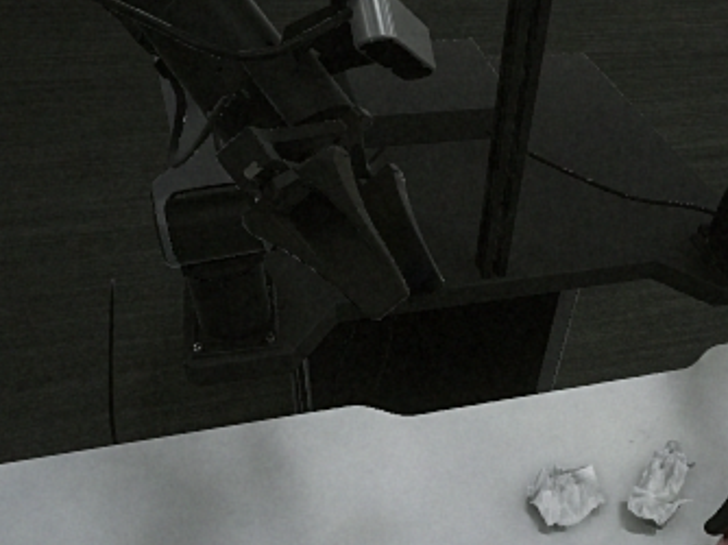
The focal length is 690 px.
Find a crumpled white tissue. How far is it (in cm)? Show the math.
Location: (572, 491)
Edges: (553, 465), (577, 522)
Size in the image = √((577 - 553)² + (522 - 465)²) = 62 px
Actual size ≈ 5.4 cm
Distance from the camera = focal length × actual size / size in the image = 690 × 5.4 / 62 = 60.1 cm
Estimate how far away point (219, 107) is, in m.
0.321
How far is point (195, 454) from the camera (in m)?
0.631
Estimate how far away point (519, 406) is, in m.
0.700
